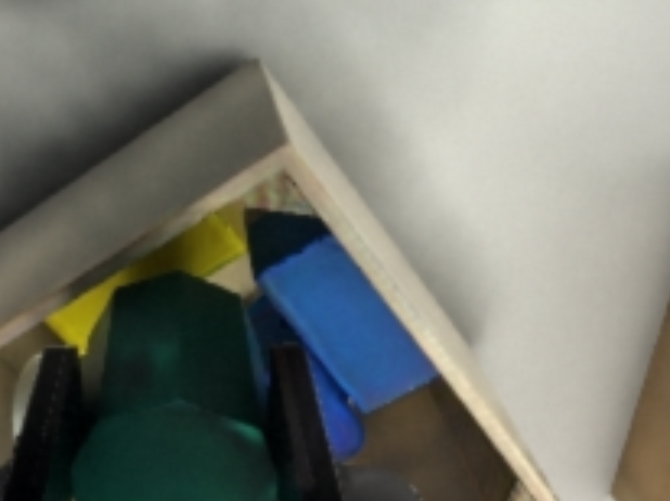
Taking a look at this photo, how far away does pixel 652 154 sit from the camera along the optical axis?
0.231 m

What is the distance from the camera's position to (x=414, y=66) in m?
0.200

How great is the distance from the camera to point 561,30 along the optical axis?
203mm

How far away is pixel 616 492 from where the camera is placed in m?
0.302

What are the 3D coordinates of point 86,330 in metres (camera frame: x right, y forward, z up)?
(-0.070, 0.189, -0.022)

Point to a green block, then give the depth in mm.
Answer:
(144, 431), 124 mm

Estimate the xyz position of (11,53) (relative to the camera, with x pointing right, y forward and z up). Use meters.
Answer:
(-0.090, 0.173, 0.054)

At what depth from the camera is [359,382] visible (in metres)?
0.216

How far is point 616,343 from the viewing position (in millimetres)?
270

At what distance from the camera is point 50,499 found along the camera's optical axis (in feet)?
0.351

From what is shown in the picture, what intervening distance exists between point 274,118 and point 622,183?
0.129m

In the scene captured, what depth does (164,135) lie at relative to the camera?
0.182 metres
